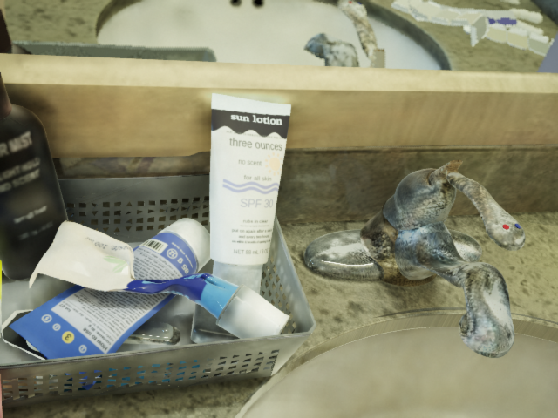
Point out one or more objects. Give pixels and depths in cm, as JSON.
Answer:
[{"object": "faucet", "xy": [410, 206], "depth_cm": 52.4}, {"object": "white squeeze tube", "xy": [237, 149], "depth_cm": 48.2}, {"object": "grey basket", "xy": [248, 362], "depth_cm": 44.7}]

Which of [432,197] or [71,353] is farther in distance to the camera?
[432,197]

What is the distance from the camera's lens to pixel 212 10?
453 mm

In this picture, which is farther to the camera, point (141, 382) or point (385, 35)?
point (385, 35)

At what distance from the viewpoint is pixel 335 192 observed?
57.7cm

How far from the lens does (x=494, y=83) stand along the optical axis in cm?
55.0

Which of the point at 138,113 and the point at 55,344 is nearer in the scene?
the point at 55,344

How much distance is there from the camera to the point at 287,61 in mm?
495

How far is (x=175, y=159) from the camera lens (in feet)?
1.675

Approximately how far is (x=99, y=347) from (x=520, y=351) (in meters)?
0.350

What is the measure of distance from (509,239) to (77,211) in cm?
29.8

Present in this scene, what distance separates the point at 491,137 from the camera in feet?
1.914

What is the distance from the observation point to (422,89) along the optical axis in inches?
20.78

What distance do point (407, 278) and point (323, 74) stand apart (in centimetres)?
17.2

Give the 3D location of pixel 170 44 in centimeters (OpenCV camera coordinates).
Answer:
(-7.1, -10.8, 46.2)

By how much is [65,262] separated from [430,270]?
0.250m

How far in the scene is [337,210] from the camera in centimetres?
59.4

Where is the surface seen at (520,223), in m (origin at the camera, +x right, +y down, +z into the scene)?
(0.223, 0.013, 0.652)
